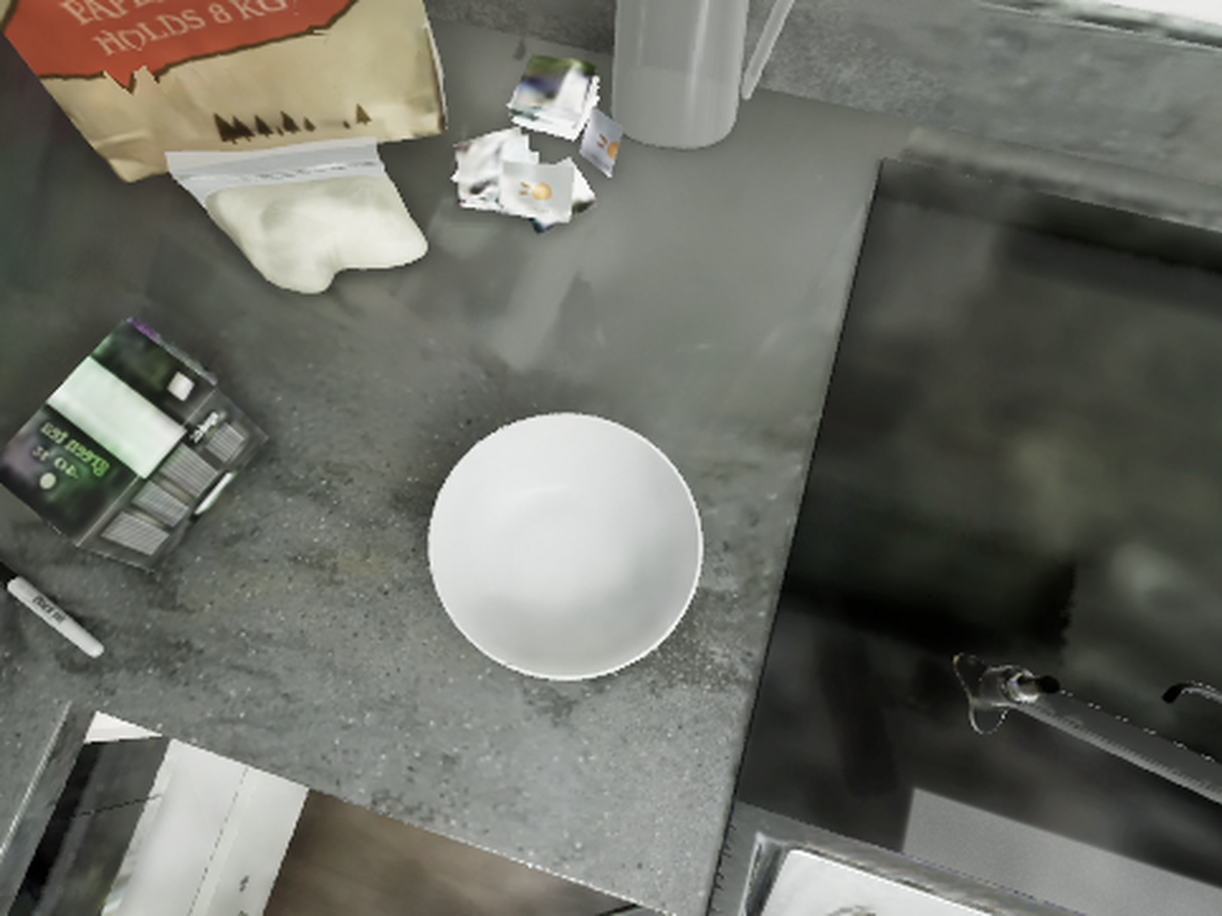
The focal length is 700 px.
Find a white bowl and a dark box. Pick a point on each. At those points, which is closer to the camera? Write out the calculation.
White bowl: pixel (550, 550), depth ≈ 49.8 cm
Dark box: pixel (102, 489), depth ≈ 43.3 cm
Depths: 43.3 < 49.8
Closer to the camera: dark box
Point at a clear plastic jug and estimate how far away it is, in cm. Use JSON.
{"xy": [659, 87], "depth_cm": 51.2}
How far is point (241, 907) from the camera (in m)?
1.03
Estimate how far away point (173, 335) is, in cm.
55.5
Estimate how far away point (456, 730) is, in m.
0.47
